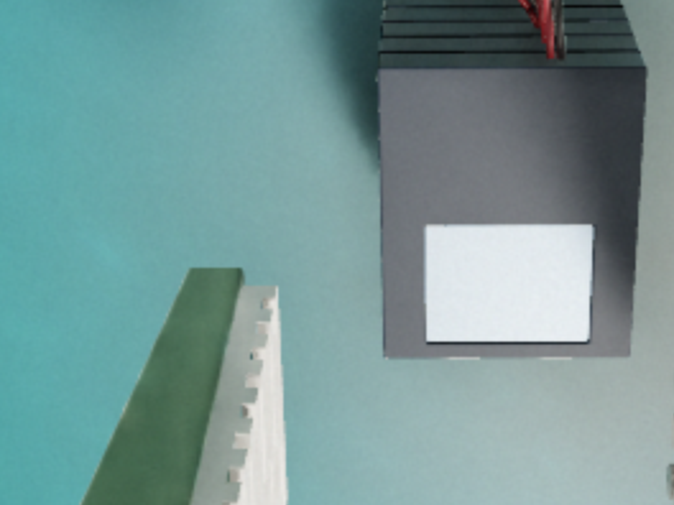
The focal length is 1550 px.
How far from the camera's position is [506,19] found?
15.4cm

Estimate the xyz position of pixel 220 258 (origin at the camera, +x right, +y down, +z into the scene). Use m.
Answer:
(-0.014, 0.001, 0.194)

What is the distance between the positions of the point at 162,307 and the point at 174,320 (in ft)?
0.243

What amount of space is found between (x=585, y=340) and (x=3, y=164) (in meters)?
0.077

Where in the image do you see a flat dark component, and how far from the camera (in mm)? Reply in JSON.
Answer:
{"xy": [481, 159], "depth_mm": 145}

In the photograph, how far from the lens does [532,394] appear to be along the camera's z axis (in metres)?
0.200

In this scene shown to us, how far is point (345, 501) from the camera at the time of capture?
8.21 inches

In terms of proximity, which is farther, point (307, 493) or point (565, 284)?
point (307, 493)

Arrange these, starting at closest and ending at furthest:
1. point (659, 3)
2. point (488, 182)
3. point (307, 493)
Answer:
point (488, 182) → point (659, 3) → point (307, 493)

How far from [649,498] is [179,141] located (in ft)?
0.258

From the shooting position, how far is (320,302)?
196 millimetres

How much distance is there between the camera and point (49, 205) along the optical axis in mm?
192

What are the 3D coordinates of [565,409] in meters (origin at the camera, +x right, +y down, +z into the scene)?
(0.030, 0.020, 0.200)

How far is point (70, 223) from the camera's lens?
0.193 meters

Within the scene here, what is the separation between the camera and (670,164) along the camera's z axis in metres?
0.185

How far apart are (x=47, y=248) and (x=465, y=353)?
6.4 cm

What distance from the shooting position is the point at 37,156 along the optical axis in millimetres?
189
